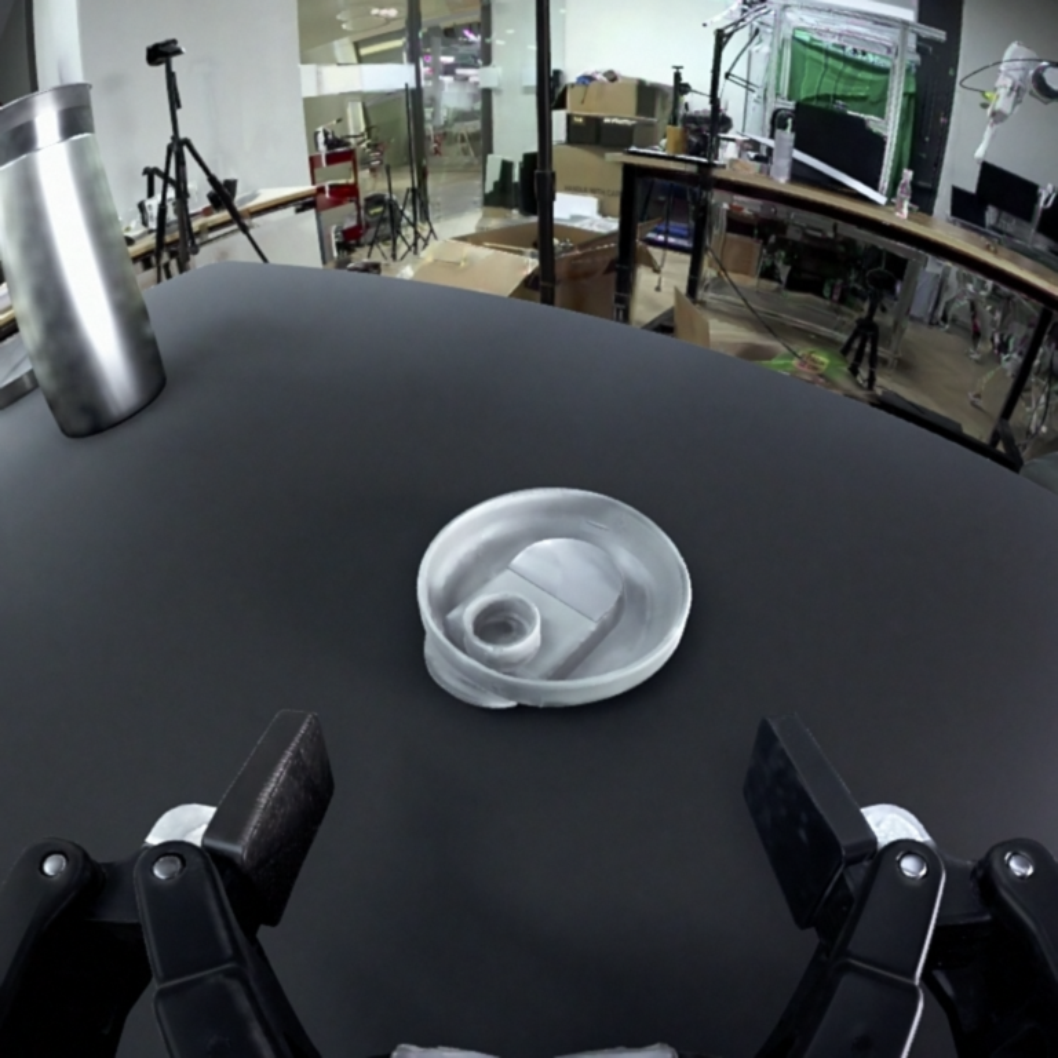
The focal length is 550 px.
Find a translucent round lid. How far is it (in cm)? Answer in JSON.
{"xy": [506, 601], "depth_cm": 16.5}
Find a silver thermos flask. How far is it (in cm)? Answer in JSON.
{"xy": [79, 288], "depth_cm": 22.7}
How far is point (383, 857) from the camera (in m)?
0.122
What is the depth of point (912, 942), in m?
0.039
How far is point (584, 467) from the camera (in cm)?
24.7
